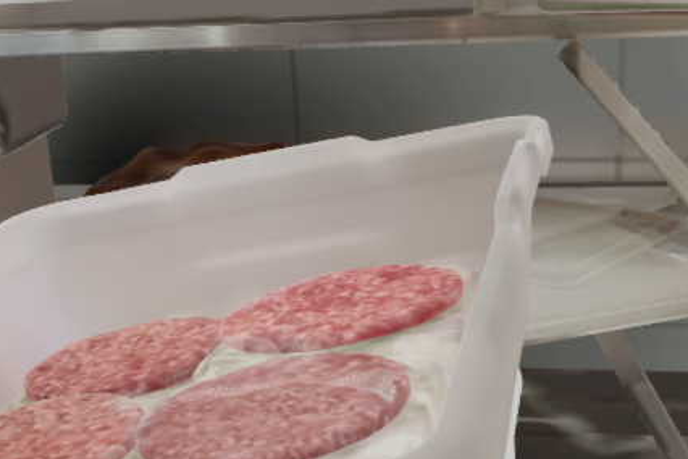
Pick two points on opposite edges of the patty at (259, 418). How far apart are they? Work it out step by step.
Actual size ≈ 14.1 cm
Endpoints: (139, 454), (407, 375)
Apparent size = √((407 − 139)² + (454 − 375)²) = 279 px
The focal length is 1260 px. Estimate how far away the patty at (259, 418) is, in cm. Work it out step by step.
Depth = focal length × actual size / apparent size = 1260 × 14.1 / 279 = 63.7 cm
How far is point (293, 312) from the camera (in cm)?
77.8
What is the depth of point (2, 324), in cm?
84.4
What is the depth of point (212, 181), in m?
0.898
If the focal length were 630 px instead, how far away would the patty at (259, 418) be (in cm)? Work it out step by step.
Depth = focal length × actual size / apparent size = 630 × 14.1 / 279 = 31.8 cm
